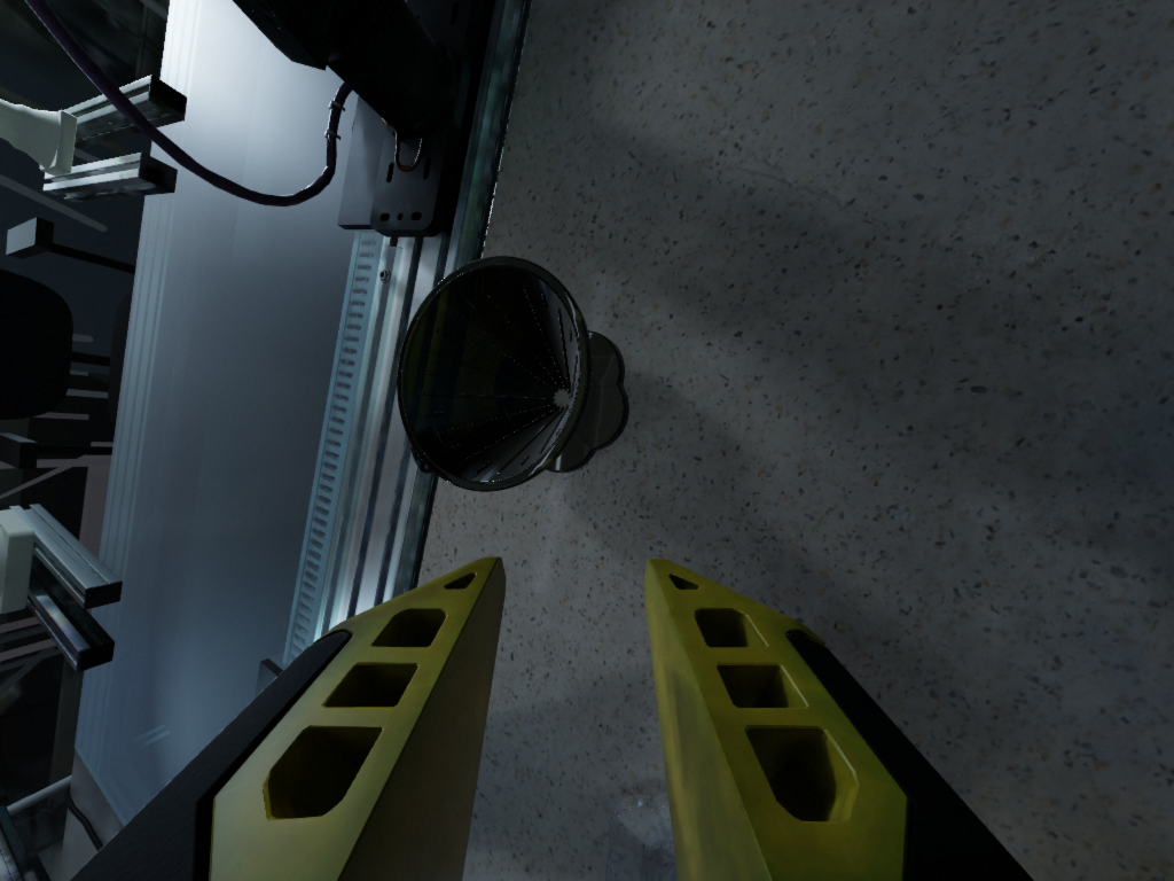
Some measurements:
### how wide the black dripper at 451,381 is, in mm?
about 122 millimeters

